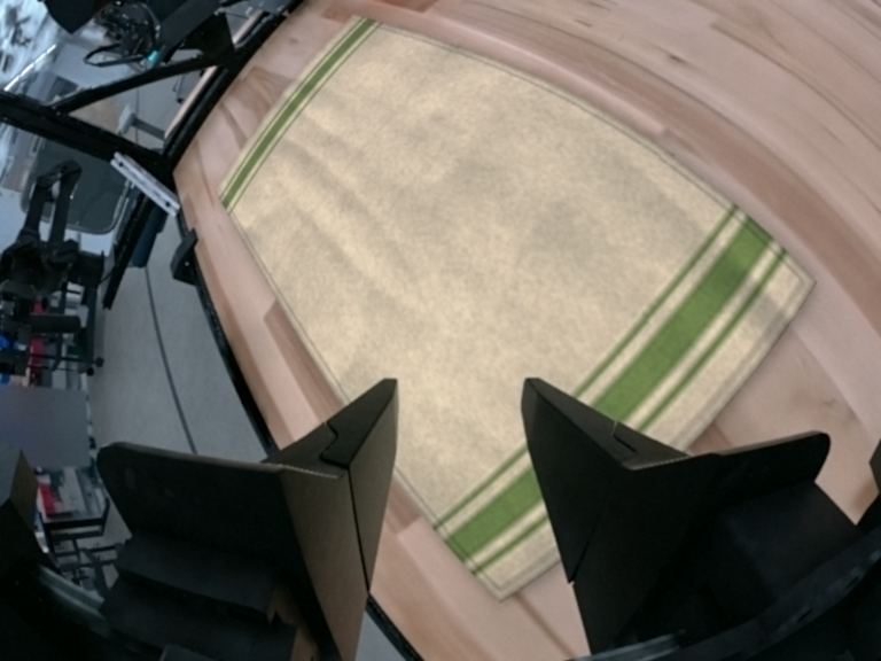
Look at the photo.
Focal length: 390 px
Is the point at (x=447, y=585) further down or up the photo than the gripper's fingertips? down
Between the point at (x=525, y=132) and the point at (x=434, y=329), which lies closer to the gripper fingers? point at (x=434, y=329)
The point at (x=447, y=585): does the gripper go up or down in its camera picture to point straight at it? down
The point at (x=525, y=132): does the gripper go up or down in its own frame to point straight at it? up
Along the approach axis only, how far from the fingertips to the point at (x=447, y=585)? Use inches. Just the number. 1.9
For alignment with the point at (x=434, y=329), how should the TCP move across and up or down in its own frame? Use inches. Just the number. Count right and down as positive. (-0.3, 1.0)
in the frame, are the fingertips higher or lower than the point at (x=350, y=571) higher
